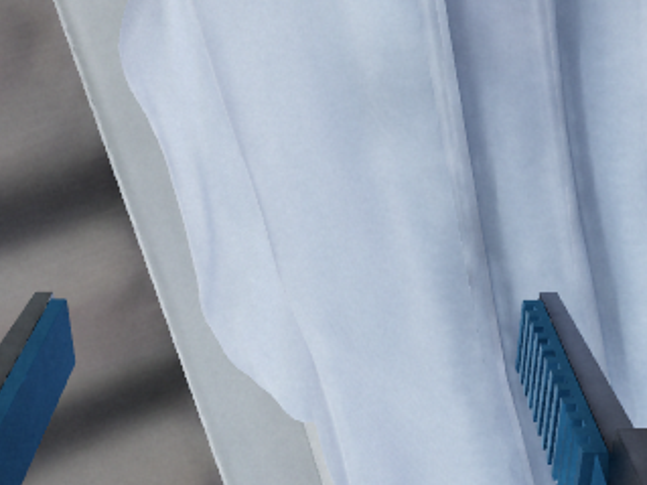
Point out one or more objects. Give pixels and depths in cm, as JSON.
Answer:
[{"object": "pale cloth", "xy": [343, 104], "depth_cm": 20.7}]

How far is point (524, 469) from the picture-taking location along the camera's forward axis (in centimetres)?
22.4

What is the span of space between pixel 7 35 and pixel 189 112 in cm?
47.0

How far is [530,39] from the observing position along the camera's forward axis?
0.600ft

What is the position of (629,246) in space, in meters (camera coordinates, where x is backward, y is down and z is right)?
(-0.202, 0.001, 0.069)

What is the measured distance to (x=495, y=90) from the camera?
7.41 inches

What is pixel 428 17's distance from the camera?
0.180m

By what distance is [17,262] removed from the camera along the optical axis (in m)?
0.788

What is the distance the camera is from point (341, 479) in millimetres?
342

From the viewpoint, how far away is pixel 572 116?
0.197 m

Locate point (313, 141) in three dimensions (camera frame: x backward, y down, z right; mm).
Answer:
(-228, -26, -3)

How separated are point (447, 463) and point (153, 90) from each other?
11.60 inches

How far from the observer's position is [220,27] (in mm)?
272
